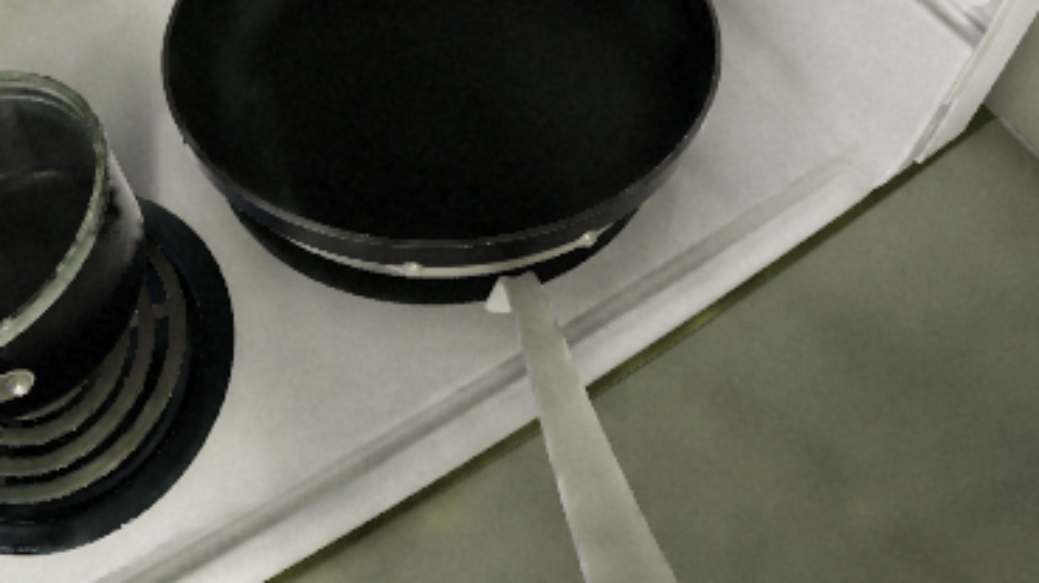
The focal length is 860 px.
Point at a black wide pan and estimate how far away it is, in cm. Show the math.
Pixel: (333, 66)
Opposite edges: (161, 70), (720, 70)
Span in the image = 720 - 161 = 559 px
True span ≈ 26.9 cm
Depth = focal length * true span / span in the image = 860 * 26.9 / 559 = 41.4 cm
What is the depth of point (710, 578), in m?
0.316
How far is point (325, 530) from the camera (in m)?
0.319
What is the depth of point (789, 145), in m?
0.435
